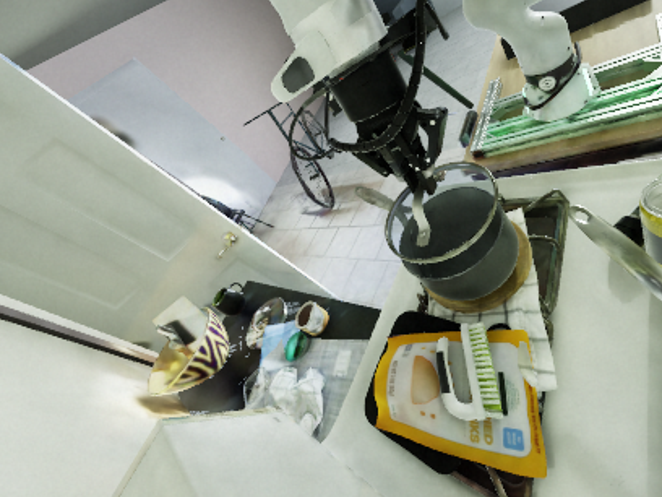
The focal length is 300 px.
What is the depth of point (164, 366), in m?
1.10
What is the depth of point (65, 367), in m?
0.98
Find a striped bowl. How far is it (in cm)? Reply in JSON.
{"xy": [169, 361], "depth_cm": 111.5}
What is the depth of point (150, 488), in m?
0.27
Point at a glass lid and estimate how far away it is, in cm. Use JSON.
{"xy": [437, 224], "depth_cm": 37.1}
